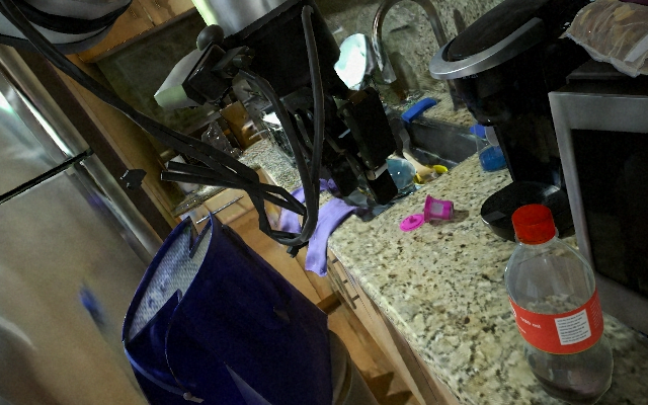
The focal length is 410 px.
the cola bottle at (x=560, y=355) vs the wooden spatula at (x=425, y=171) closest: the cola bottle
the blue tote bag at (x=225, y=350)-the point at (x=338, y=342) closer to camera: the blue tote bag at (x=225, y=350)
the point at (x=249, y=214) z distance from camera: 166.7 centimeters
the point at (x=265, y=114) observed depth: 139.6 centimeters
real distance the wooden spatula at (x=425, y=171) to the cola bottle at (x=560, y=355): 71.6 centimeters
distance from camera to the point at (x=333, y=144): 33.1 centimeters
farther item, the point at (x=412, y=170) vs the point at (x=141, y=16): the point at (x=141, y=16)
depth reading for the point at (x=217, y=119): 168.4 centimeters
